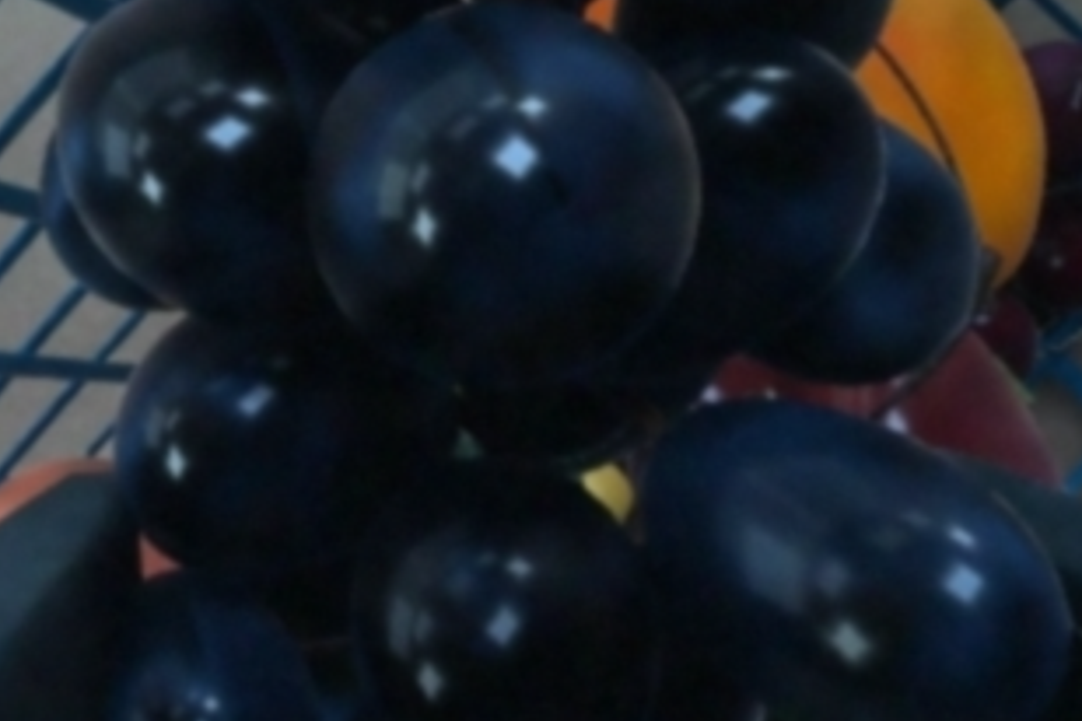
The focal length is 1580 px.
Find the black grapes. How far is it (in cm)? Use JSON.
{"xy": [905, 635], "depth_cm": 7.4}
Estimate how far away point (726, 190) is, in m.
0.077
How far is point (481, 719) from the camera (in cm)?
7.5
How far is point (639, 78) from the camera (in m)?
0.062
